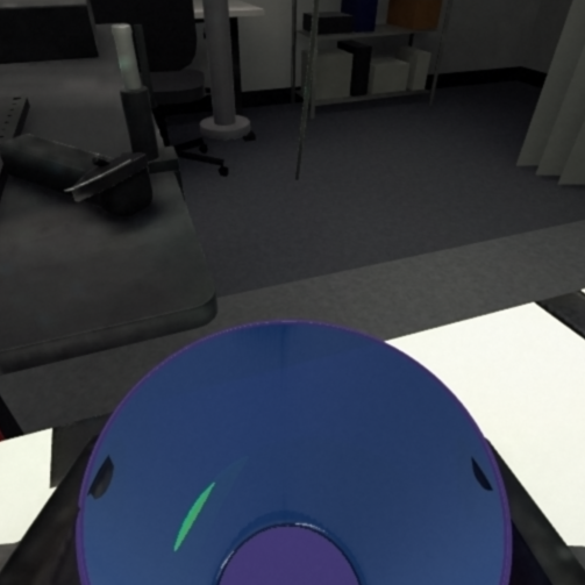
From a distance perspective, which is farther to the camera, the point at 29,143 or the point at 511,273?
the point at 511,273

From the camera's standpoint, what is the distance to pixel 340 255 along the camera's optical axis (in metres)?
1.74

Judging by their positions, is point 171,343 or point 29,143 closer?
point 29,143

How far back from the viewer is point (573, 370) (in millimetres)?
272

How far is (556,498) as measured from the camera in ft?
0.69

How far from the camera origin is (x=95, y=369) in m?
1.26

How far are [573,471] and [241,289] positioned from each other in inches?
54.42

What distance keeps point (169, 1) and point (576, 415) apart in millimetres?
1957

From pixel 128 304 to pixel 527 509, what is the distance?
0.830ft

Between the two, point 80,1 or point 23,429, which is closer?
point 80,1

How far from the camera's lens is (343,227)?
1905 mm

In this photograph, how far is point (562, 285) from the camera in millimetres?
1607

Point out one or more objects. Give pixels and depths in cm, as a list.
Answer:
- blue cup [308,503]: 14.7 cm

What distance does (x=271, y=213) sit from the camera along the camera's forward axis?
6.541 ft

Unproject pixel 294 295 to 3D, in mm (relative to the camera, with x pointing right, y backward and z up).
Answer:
(4, -1535, -6)

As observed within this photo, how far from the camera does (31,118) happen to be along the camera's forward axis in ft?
1.79

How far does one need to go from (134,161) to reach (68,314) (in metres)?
0.14

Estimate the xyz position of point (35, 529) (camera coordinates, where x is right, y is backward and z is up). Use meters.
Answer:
(-0.042, -0.070, -0.038)
